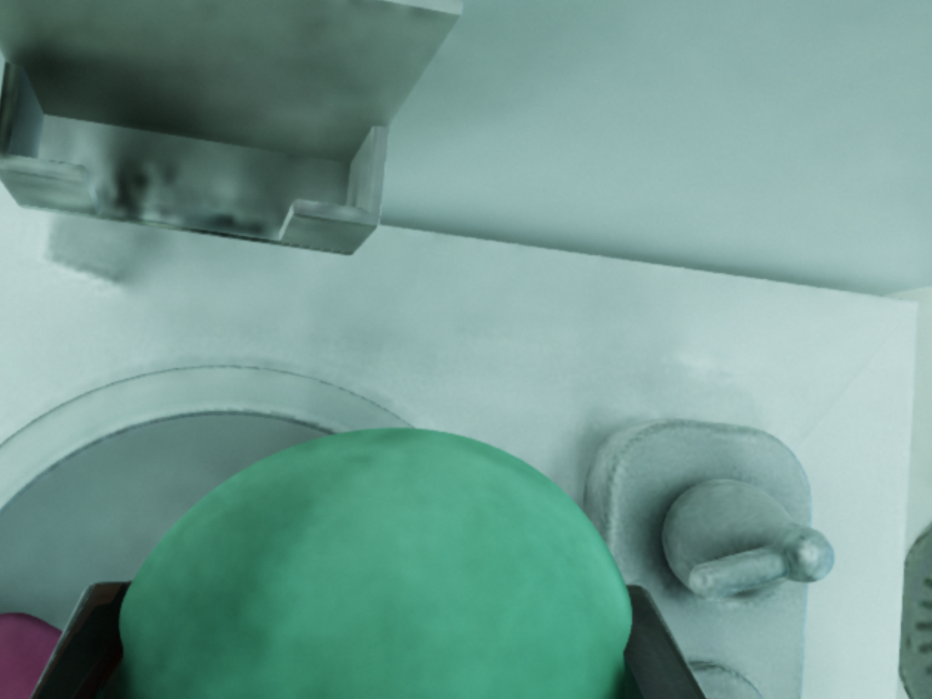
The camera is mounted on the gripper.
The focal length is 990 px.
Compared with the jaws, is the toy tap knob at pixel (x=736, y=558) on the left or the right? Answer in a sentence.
For alignment with the toy tap knob at pixel (x=736, y=558), the direction of travel is right.

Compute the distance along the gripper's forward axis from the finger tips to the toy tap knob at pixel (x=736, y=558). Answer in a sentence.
Measured along the approach axis, the fingertips are short of the toy tap knob at pixel (x=736, y=558) by 86 mm.

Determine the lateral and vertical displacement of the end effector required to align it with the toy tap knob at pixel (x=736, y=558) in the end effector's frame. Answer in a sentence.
The alignment correction needed for the toy tap knob at pixel (x=736, y=558) in the gripper's own frame is 80 mm right and 33 mm down.

